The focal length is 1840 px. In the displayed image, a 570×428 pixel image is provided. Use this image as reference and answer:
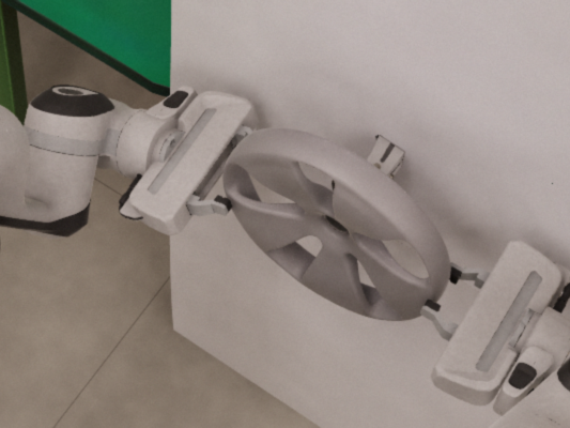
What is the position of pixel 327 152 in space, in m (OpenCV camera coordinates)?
(0.047, -0.067, 2.011)

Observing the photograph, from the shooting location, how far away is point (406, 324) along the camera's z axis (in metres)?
2.540

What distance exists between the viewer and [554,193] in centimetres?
204.8

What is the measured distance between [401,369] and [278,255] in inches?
19.48

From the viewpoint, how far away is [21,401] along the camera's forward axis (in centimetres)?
308.8

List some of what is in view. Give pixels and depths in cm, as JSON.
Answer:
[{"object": "gray wheel", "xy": [403, 297], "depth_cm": 211.6}]

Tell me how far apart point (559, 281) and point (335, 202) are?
284mm

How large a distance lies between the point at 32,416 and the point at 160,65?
883 millimetres

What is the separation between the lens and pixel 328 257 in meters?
2.172

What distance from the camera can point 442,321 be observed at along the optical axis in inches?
81.68

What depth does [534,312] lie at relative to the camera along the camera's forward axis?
2.087 meters

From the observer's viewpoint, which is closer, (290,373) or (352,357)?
(352,357)

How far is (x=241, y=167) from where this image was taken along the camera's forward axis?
2160 mm

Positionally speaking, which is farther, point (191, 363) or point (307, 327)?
point (191, 363)

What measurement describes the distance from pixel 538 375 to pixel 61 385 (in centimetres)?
126.7

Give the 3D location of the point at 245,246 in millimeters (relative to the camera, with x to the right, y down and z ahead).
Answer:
(-57, 47, 2662)

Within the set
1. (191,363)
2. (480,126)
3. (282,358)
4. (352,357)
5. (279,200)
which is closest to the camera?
(480,126)

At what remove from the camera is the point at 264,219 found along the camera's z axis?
2173 mm
